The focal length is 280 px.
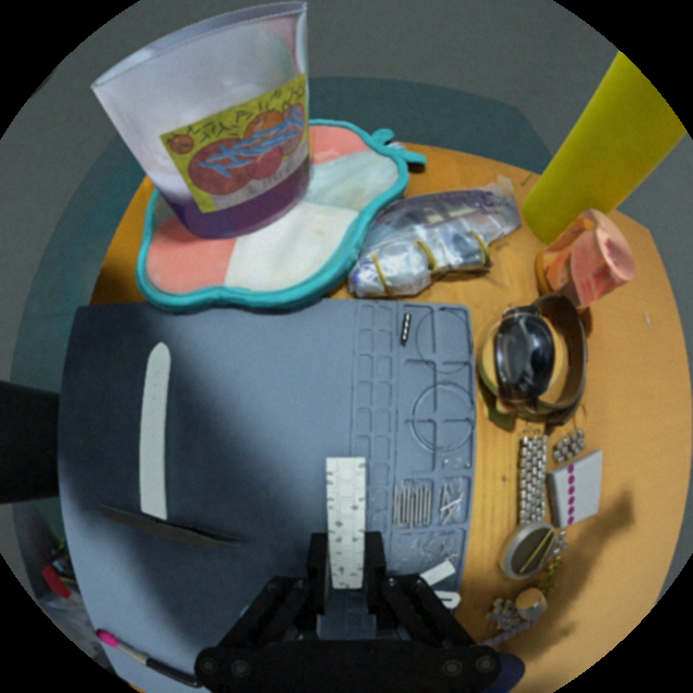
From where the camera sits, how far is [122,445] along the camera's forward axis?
0.12 metres

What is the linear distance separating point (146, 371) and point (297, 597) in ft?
0.44

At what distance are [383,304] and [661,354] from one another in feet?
0.89

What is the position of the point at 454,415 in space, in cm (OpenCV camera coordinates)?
(5.3, 3.4, 12.7)

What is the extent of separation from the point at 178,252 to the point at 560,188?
0.24m

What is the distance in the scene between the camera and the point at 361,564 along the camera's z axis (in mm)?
100

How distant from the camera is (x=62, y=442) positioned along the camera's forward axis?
0.389ft

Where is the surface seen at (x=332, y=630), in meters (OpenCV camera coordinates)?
(-0.007, 0.157, 0.096)

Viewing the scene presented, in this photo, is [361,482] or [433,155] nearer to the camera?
[361,482]

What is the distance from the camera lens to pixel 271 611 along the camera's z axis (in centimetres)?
7.1

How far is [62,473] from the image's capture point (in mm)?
112

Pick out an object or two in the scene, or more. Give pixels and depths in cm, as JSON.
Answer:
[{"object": "white strap", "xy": [154, 402], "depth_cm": 12.4}, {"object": "translucent plastic jug", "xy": [216, 126], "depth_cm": 7.3}, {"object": "black watch", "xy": [530, 371], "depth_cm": 10.8}]

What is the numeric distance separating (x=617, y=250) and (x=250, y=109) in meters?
0.19

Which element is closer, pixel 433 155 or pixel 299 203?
pixel 299 203

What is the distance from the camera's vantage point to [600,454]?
0.11m

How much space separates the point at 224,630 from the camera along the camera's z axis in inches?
3.63

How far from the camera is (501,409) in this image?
117mm

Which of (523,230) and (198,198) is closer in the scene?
(198,198)
